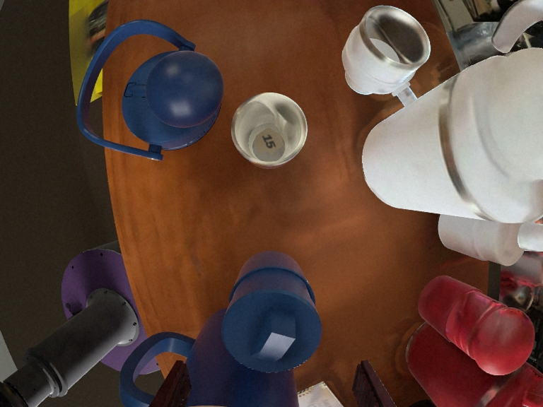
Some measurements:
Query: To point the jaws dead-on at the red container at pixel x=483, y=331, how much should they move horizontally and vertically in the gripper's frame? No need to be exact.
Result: Right: 21 cm; down: 4 cm
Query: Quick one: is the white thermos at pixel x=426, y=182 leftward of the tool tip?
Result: No
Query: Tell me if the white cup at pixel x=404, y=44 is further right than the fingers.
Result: Yes
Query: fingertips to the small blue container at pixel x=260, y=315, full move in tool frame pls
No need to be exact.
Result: Left: 1 cm; up: 2 cm; forward: 5 cm
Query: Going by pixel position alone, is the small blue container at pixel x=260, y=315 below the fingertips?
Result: No
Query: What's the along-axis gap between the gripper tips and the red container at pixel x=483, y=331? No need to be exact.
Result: 6 cm
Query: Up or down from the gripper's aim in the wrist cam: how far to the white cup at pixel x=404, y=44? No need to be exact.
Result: Up: 25 cm
